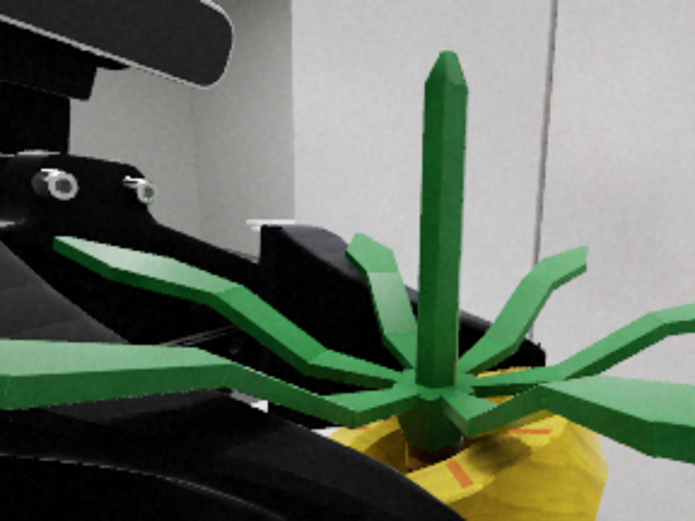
[request] Range to the surface at 488,230 in cm?
[reply] 39.8
[request] Depth of the surface at 273,252 from the viewer in cm?
[reply] 12.0
[request] What's the depth of the surface at 471,338 in this frame in cm?
[reply] 9.4
[request] How far apart are the surface at 599,30 and the surface at 669,6 in real space, point to point in cm?
[reply] 5.1
[request] How long would a straight line from the surface at 384,449 to the surface at 488,230 be in cm?
[reply] 34.5
[request] what depth is the surface at 247,307 at
Report lengths in cm.
[reply] 8.2
